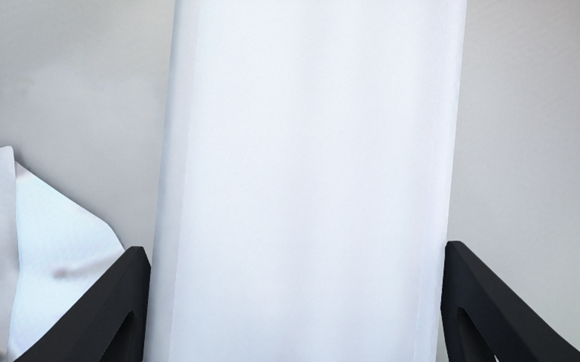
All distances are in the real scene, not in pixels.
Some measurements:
| the spot at pixel (142, 270) → the spot at pixel (406, 256) length | 2.5 in |
| depth of the spot at pixel (201, 317) | 3.9 in |
| distance camera to the spot at pixel (414, 296) | 3.9 in |
| the spot at pixel (247, 153) camera distance | 3.9 in |
| camera-to-spot at pixel (142, 270) distance | 4.1 in |
| the spot at pixel (411, 216) depth estimate | 3.9 in |
| distance camera to the spot at pixel (370, 265) | 3.9 in |
